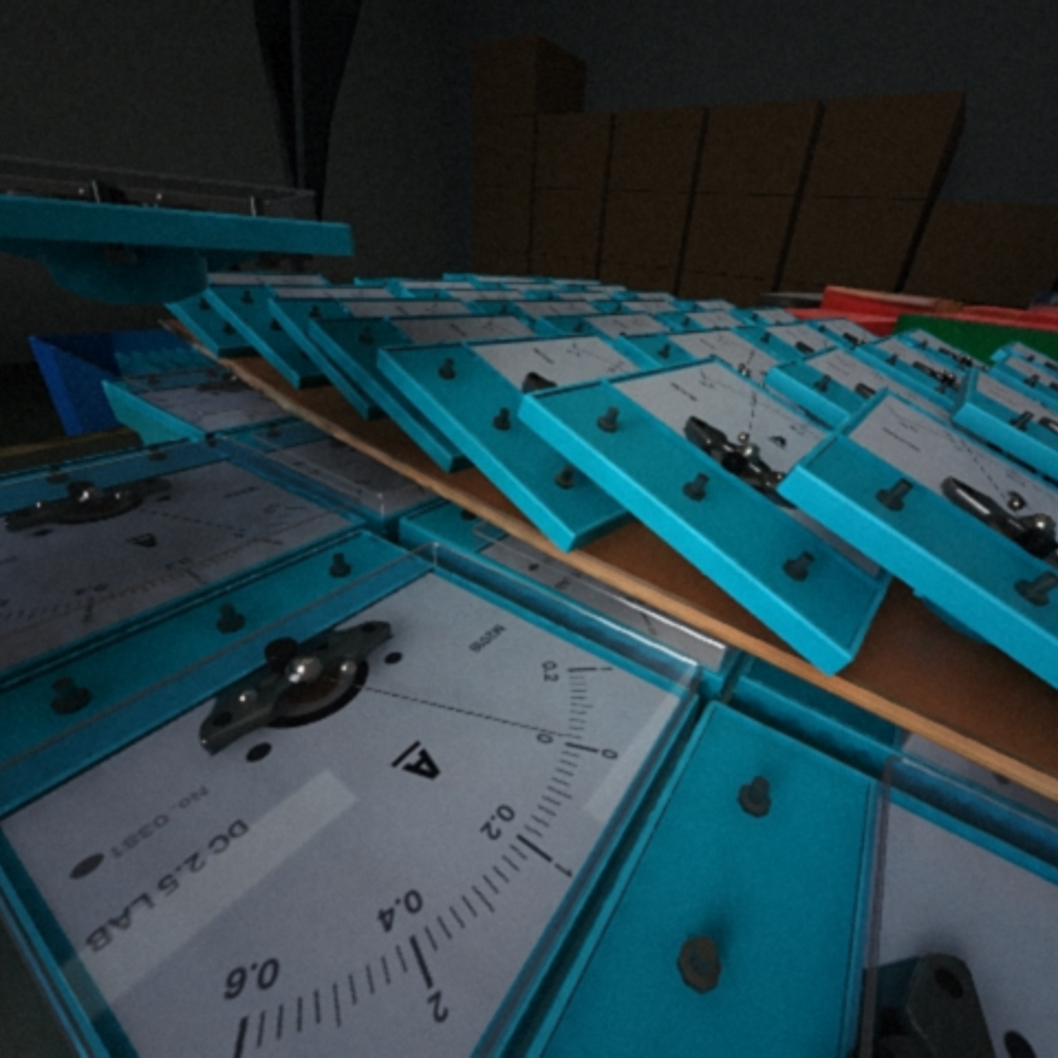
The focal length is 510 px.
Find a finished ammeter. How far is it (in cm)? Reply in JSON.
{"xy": [662, 444], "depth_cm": 13.7}
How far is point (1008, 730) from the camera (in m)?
0.093
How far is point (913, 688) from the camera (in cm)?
10.1
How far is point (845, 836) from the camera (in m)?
0.087
